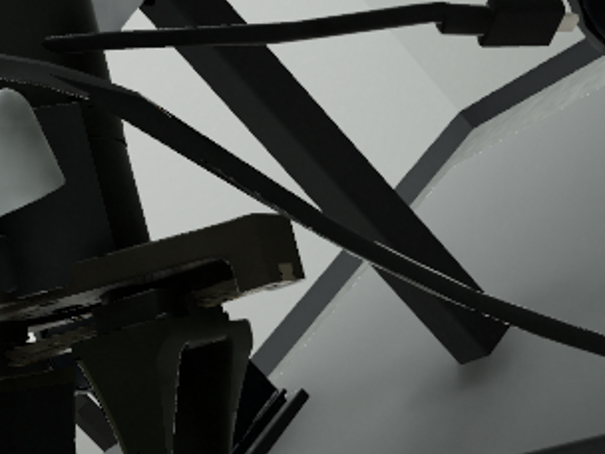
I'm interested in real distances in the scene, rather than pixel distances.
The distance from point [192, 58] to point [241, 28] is 433mm.
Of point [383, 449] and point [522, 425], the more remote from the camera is point [383, 449].
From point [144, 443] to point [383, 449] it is 492mm.
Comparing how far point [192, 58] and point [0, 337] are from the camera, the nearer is point [0, 337].
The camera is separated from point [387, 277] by 841mm.
